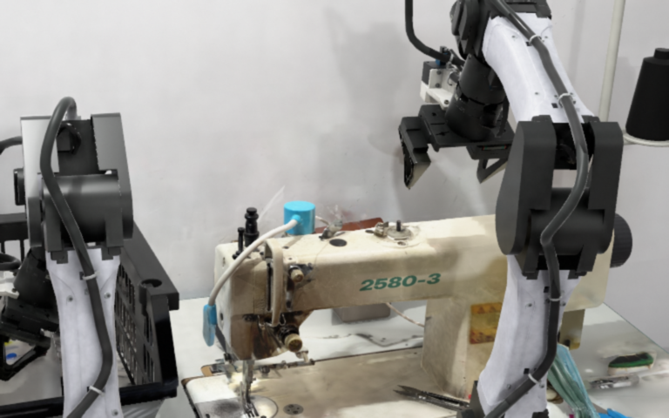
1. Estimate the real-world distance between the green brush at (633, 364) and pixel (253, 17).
0.72m
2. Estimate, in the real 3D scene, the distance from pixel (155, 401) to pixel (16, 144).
0.33m
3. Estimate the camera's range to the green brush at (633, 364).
1.49m
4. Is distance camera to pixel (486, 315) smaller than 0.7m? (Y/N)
N
